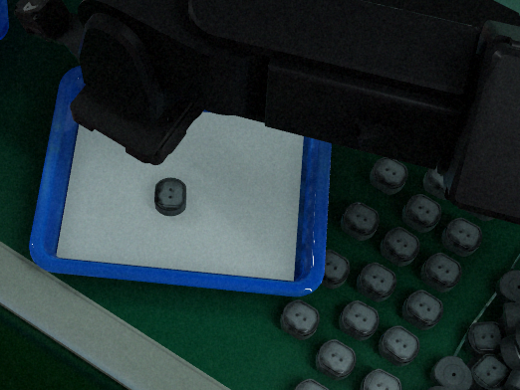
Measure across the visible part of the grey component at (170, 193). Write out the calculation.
Actual size ~ 3.0 cm
Edge pixels: (170, 177), (170, 215)
Size in pixels = 215 - 177 = 38 px
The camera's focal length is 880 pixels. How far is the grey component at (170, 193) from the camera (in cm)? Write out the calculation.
Distance = focal length * actual size / size in pixels = 880 * 3.0 / 38 = 69.5 cm
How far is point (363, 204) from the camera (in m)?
0.68
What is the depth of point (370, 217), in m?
0.67
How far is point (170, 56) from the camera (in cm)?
48.6
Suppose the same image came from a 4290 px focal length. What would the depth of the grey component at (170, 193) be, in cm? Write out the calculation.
Distance = focal length * actual size / size in pixels = 4290 * 3.0 / 38 = 338.7 cm
